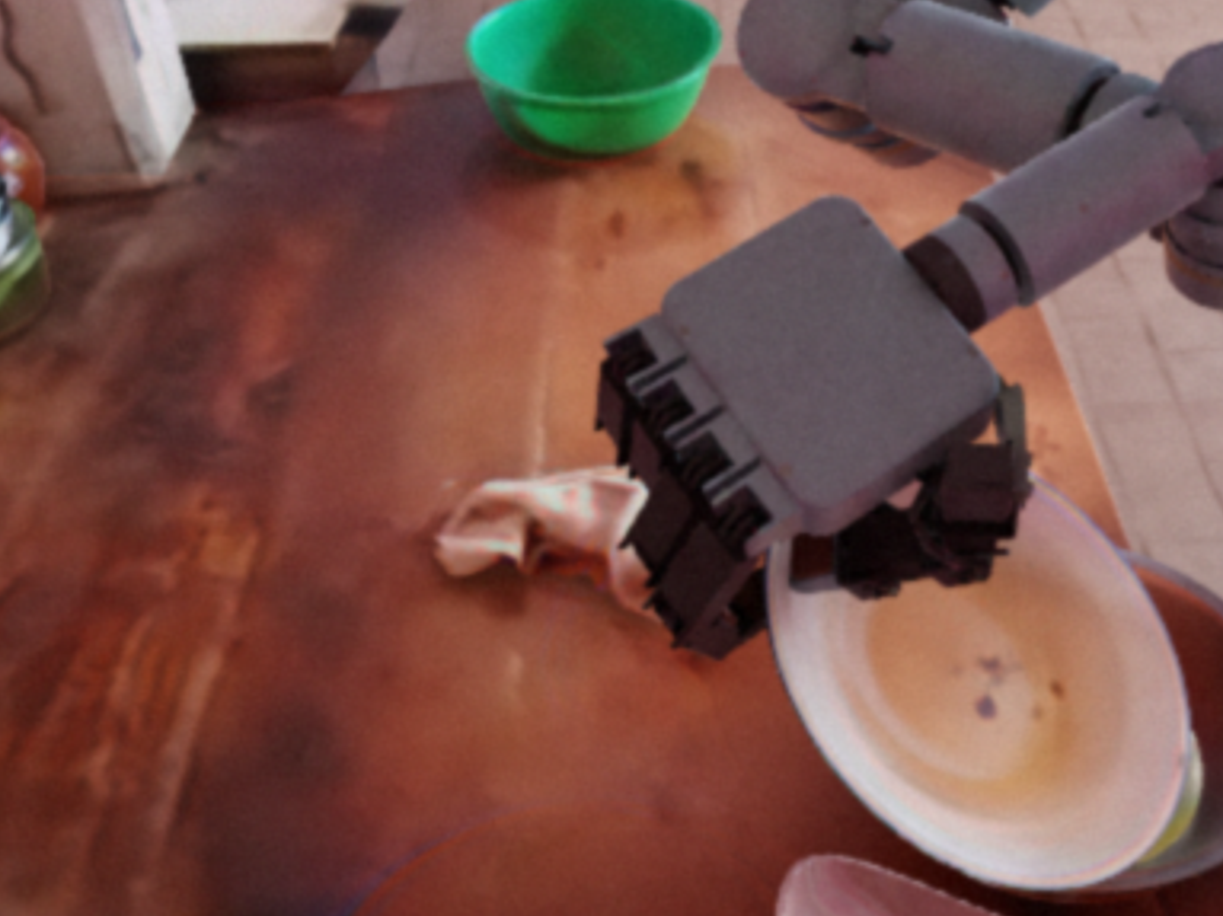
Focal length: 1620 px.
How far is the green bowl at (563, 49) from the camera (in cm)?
133.0
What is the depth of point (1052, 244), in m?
0.61
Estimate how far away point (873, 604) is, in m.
0.68
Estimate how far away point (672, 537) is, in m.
0.59
